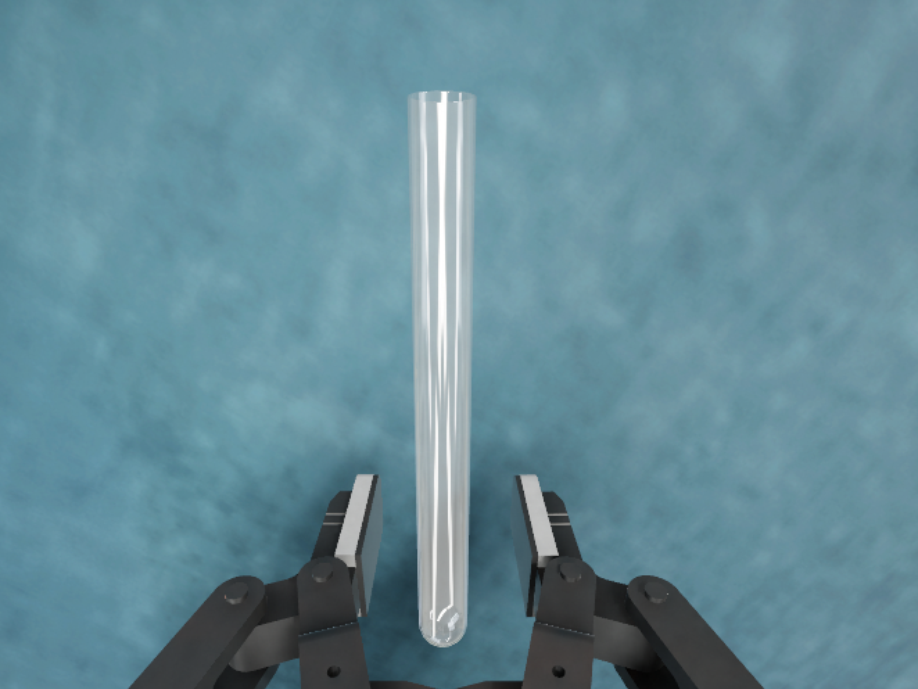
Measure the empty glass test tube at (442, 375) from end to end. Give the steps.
Actual size: about 19.2 cm
Edges: (442, 90), (442, 647)
Apparent size = 647 - 90 = 557 px
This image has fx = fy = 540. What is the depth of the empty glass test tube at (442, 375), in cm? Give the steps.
Distance from the camera = focal length * actual size / apparent size = 540 * 19.2 / 557 = 18.6 cm
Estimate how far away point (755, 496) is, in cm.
21.5
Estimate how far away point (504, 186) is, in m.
0.17
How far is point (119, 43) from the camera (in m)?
0.16
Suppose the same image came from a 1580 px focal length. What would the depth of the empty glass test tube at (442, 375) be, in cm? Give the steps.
Distance from the camera = focal length * actual size / apparent size = 1580 * 19.2 / 557 = 54.5 cm
